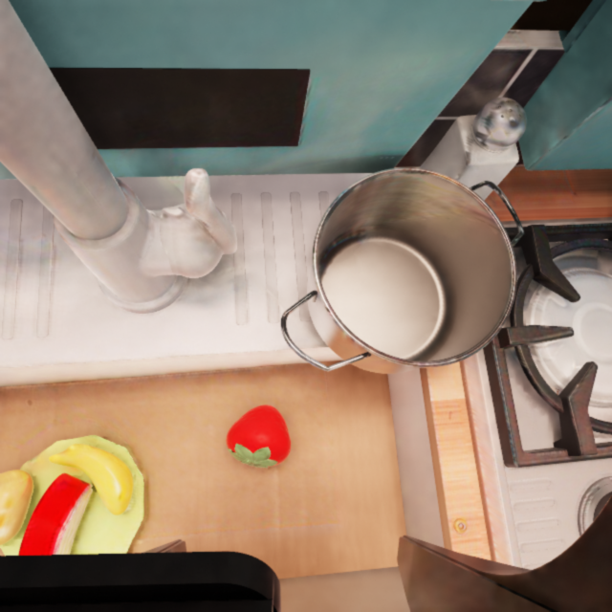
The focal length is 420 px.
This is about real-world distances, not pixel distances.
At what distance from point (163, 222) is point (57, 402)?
20.3cm

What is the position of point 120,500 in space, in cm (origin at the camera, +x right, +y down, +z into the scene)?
(-12.1, 12.7, 27.6)

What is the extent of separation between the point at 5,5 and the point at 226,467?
0.282m

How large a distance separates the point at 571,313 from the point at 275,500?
0.749 ft

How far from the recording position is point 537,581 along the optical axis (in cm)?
6.9

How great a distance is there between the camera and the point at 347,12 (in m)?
0.116

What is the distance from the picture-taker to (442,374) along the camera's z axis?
0.246 metres

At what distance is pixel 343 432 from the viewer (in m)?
0.315

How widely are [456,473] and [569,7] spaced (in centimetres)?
27.8

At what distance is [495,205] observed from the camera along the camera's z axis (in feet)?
0.910

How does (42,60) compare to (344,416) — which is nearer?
(42,60)

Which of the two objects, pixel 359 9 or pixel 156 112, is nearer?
pixel 359 9

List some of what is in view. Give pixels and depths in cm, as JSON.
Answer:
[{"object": "silver metal pot", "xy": [391, 248], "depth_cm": 25.9}, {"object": "yellow banana", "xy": [88, 459], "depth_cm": 28.1}, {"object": "tap lever", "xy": [189, 242], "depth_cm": 19.4}, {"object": "strawberry", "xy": [246, 436], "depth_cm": 27.5}]

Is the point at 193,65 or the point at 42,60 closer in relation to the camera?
the point at 42,60

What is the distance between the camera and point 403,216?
241 millimetres

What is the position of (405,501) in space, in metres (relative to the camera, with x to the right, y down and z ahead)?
(0.071, 0.139, 0.299)

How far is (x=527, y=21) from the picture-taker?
25.5 centimetres

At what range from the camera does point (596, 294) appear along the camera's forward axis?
0.813 ft
